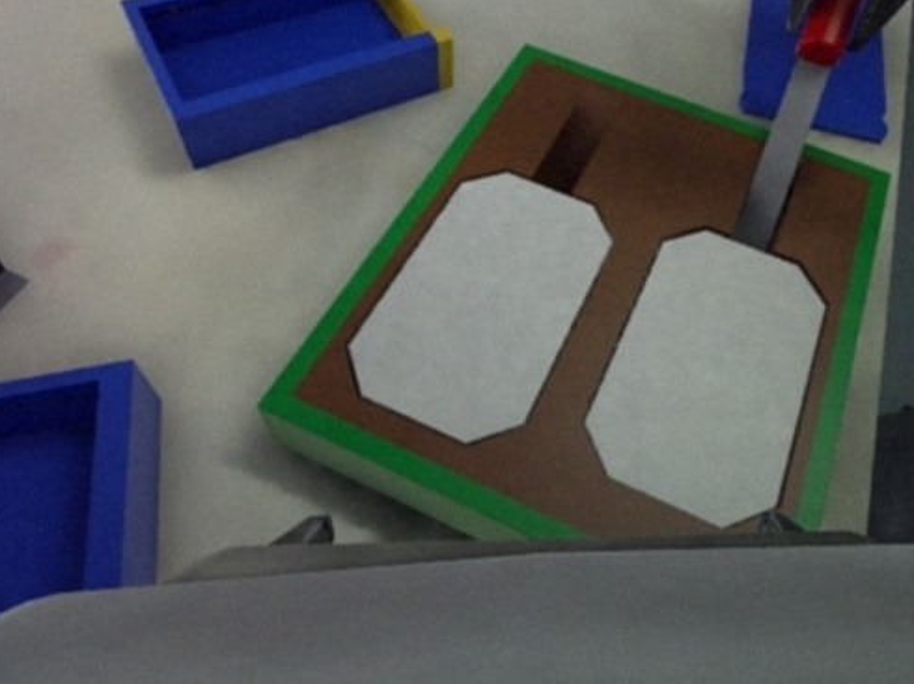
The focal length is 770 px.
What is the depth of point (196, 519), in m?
0.197
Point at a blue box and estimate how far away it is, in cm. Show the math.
Position in the image: (321, 13)
Opposite edges: (156, 85), (412, 2)
Span in pixels = √((412 - 156)² + (85 - 2)²) = 269 px
Physical span ≈ 10.2 cm
Depth = focal length × physical span / span in pixels = 770 × 10.2 / 269 = 29.2 cm
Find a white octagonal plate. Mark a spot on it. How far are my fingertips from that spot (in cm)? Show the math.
Where the fingertips would meet: pixel (546, 523), depth ≈ 13.7 cm
White octagonal plate: pixel (687, 381), depth ≈ 21.0 cm
Forward = object depth - fingertip depth = 21.0 - 13.7 = 7.3 cm
Right of the fingertips ≈ 3.8 cm
Down from the fingertips ≈ -1.1 cm
Distance = √(forward² + right² + down²) = √(7.3² + 3.8² + (-1.1)²) = 8.3 cm
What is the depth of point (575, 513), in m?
0.185
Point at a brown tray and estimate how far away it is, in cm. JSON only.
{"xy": [560, 481], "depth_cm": 18.9}
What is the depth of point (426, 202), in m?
0.239
